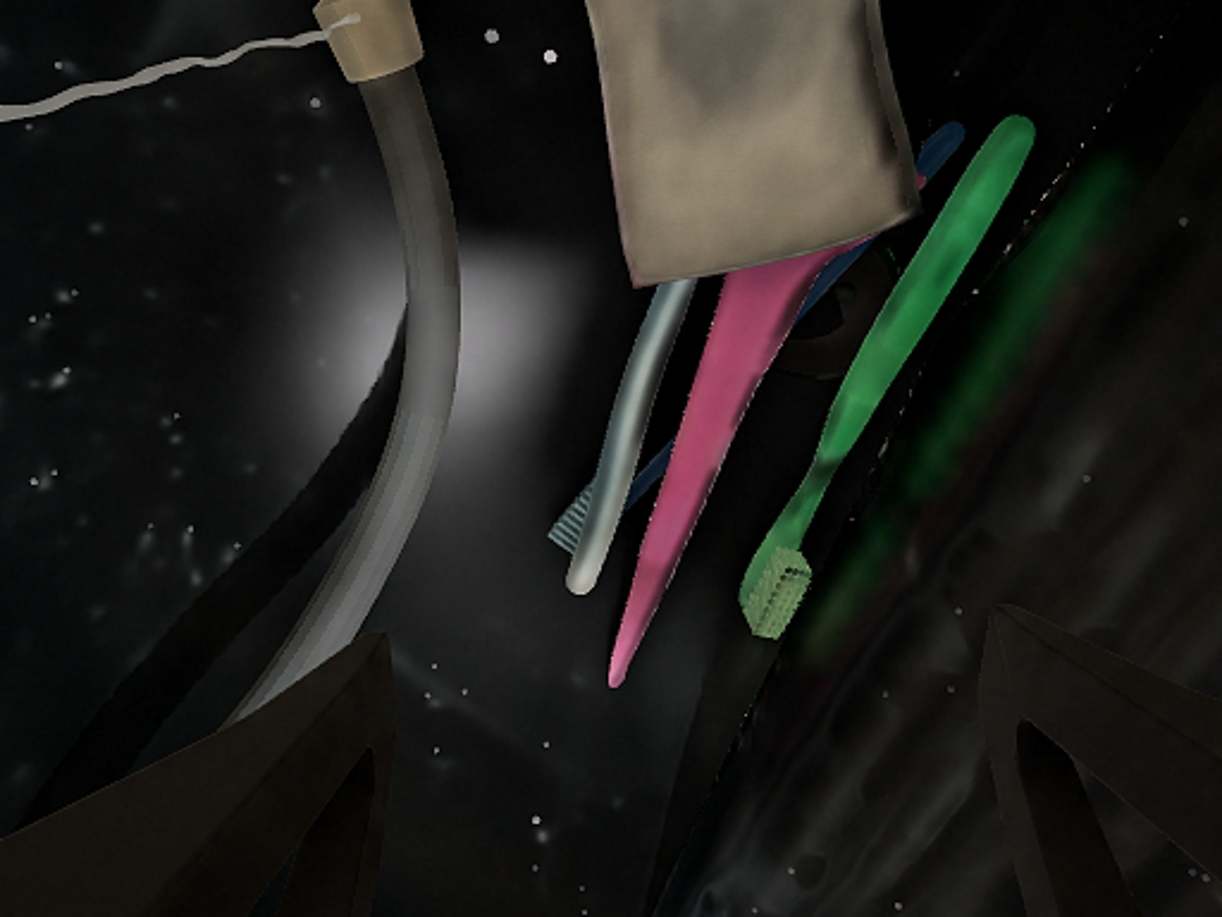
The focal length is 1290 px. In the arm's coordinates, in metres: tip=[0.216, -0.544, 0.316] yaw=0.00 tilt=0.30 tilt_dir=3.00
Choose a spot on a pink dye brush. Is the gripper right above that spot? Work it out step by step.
Pink dye brush: pixel (776, 294)
Spot straight below the gripper: (883, 212)
Error right in the picture ~ -0.030 m
Error up in the picture ~ -0.031 m
Picture right, in the arm's axes = (cos(yaw), sin(yaw)) = (cos(0.00), sin(0.00)) = (1.000, 0.000)
Picture up, in the arm's axes = (-sin(yaw), cos(yaw)) = (0.000, 1.000)
Move = error right * picture right + error up * picture up = -0.030 * (1.000, 0.000) + (-0.031) * (0.000, 1.000) = (-0.030, -0.031) m
New position = tip + move = (0.216, -0.544) + (-0.030, -0.031) = (0.186, -0.575) m
Distance to move = sqrt((-0.030)**2 + (-0.031)**2) = 0.043 m
Lined up (within 0.02 m)? 0.043 >= 0.02, so no
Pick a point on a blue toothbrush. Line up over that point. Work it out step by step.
Blue toothbrush: pixel (936, 144)
Spot straight below the gripper: (883, 212)
Error right in the picture ~ 0.011 m
Error up in the picture ~ 0.013 m
Picture right, in the arm's axes = (cos(yaw), sin(yaw)) = (cos(0.00), sin(0.00)) = (1.000, 0.000)
Picture up, in the arm's axes = (-sin(yaw), cos(yaw)) = (0.000, 1.000)
Move = error right * picture right + error up * picture up = 0.011 * (1.000, 0.000) + 0.013 * (0.000, 1.000) = (0.011, 0.013) m
New position = tip + move = (0.216, -0.544) + (0.011, 0.013) = (0.227, -0.531) m
Distance to move = sqrt(0.011**2 + 0.013**2) = 0.017 m
Lined up to begin with (within 0.02 m)? 0.017 < 0.02, so yes
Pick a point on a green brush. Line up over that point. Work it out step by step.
Green brush: pixel (893, 328)
Spot straight below the gripper: (883, 212)
Error right in the picture ~ 0.005 m
Error up in the picture ~ -0.039 m
Picture right, in the arm's axes = (cos(yaw), sin(yaw)) = (cos(0.00), sin(0.00)) = (1.000, 0.000)
Picture up, in the arm's axes = (-sin(yaw), cos(yaw)) = (0.000, 1.000)
Move = error right * picture right + error up * picture up = 0.005 * (1.000, 0.000) + (-0.039) * (0.000, 1.000) = (0.005, -0.039) m
New position = tip + move = (0.216, -0.544) + (0.005, -0.039) = (0.221, -0.583) m
Distance to move = sqrt(0.005**2 + (-0.039)**2) = 0.039 m
Lined up to begin with (within 0.02 m)? 0.039 >= 0.02, so no
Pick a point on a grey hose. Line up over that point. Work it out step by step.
Grey hose: pixel (385, 79)
Spot straight below the gripper: (883, 212)
Error right in the picture ~ -0.138 m
Error up in the picture ~ 0.030 m
Picture right, in the arm's axes = (cos(yaw), sin(yaw)) = (cos(0.00), sin(0.00)) = (1.000, 0.000)
Picture up, in the arm's axes = (-sin(yaw), cos(yaw)) = (0.000, 1.000)
Move = error right * picture right + error up * picture up = -0.138 * (1.000, 0.000) + 0.030 * (0.000, 1.000) = (-0.138, 0.030) m
New position = tip + move = (0.216, -0.544) + (-0.138, 0.030) = (0.078, -0.514) m
Distance to move = sqrt((-0.138)**2 + 0.030**2) = 0.141 m
Lined up to begin with (within 0.02 m)? 0.141 >= 0.02, so no
